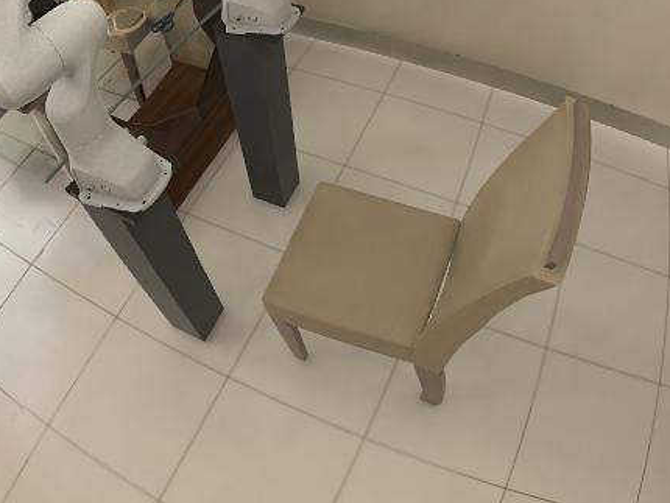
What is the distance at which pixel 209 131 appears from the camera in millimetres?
2023

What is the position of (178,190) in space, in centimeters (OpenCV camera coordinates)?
(-60.6, -22.9, 187.3)

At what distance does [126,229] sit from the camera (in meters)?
1.04

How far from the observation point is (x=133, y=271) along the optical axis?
1.32m

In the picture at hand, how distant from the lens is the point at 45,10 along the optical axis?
1099 millimetres

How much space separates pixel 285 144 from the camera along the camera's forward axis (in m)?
1.73

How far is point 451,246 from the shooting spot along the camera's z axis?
1296 millimetres

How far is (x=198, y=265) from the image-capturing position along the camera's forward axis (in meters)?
1.43

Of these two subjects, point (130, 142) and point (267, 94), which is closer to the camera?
point (130, 142)

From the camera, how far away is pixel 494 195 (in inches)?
41.62

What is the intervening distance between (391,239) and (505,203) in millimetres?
392

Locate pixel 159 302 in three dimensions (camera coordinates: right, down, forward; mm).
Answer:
(-538, 167, 1488)

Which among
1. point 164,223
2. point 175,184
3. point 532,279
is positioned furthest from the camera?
point 175,184

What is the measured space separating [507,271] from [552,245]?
9.0 cm

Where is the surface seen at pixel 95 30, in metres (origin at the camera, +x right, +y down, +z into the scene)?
(-0.408, -0.368, 0.728)

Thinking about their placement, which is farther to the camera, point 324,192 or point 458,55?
point 458,55

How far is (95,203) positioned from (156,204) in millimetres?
181

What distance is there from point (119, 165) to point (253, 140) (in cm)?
79.7

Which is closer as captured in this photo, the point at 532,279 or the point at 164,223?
the point at 532,279

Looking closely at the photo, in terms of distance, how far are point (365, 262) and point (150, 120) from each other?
1.34 metres

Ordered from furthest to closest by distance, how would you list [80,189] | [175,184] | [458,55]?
[458,55], [175,184], [80,189]

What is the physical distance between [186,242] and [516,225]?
2.800 ft

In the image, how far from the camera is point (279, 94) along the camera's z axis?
59.93 inches
